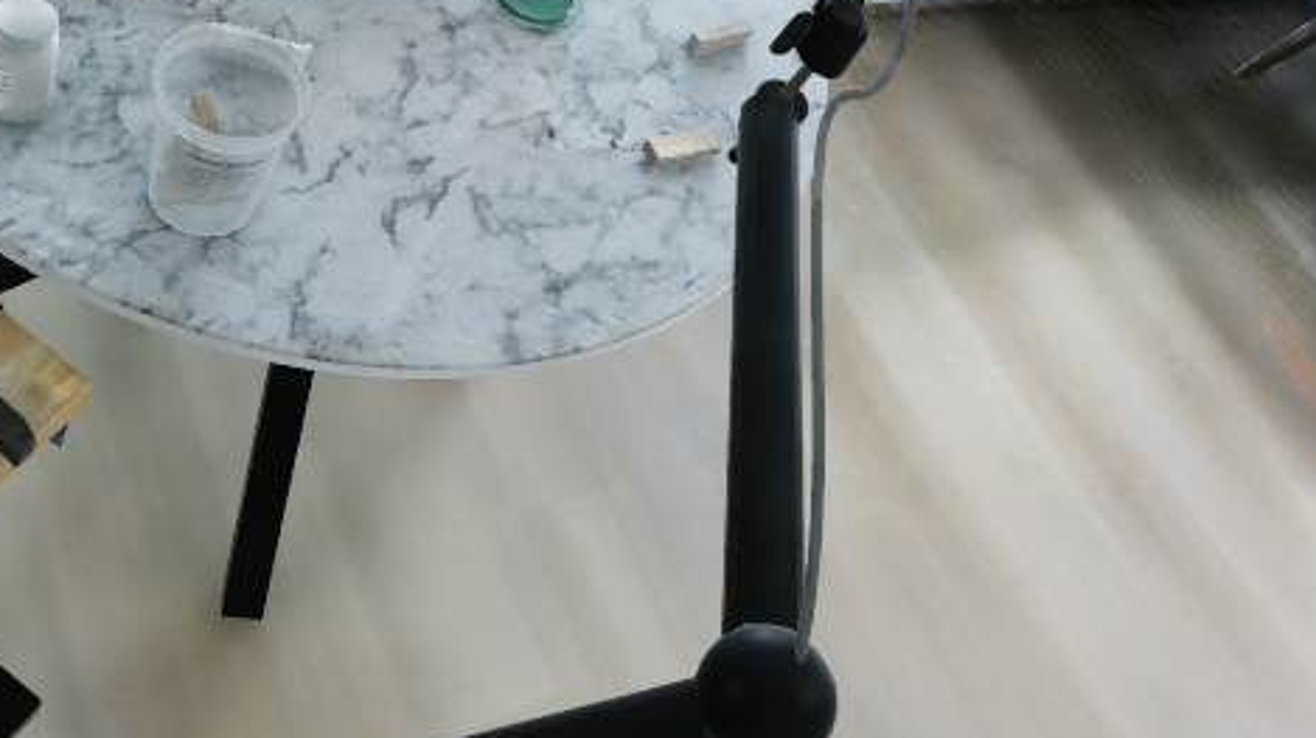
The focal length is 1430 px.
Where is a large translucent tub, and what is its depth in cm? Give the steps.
Location: (262, 108)
Edge pixels: (227, 232), (233, 25)
Span in the image = √((233 − 227)² + (232 − 25)²) = 207 px
Actual span ≈ 16.2 cm
Depth = focal length × actual span ÷ span in the image = 1430 × 16.2 ÷ 207 = 111.9 cm
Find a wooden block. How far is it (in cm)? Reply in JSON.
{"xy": [705, 147], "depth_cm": 135.2}
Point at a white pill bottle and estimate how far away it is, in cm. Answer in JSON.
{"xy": [15, 79], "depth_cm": 109.5}
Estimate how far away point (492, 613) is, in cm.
183.0
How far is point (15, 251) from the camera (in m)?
1.07
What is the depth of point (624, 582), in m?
1.92
